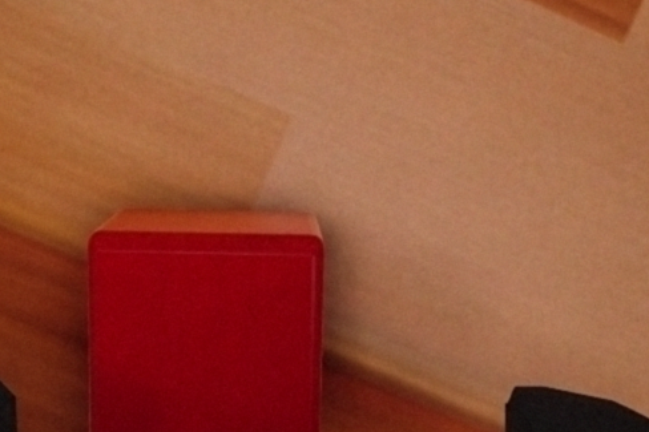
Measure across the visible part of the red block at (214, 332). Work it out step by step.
Physical size ≈ 2.9 cm
Endpoints: (89, 331), (322, 334)
Size in pixels = √((322 - 89)² + (334 - 331)²) = 233 px
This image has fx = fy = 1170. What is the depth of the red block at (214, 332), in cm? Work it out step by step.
Depth = focal length · physical size / size in pixels = 1170 · 2.9 / 233 = 14.6 cm
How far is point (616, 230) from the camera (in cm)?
17.6
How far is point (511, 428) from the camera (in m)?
0.12
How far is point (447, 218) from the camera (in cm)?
17.5
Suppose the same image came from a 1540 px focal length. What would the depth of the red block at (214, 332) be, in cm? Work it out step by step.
Depth = focal length · physical size / size in pixels = 1540 · 2.9 / 233 = 19.2 cm
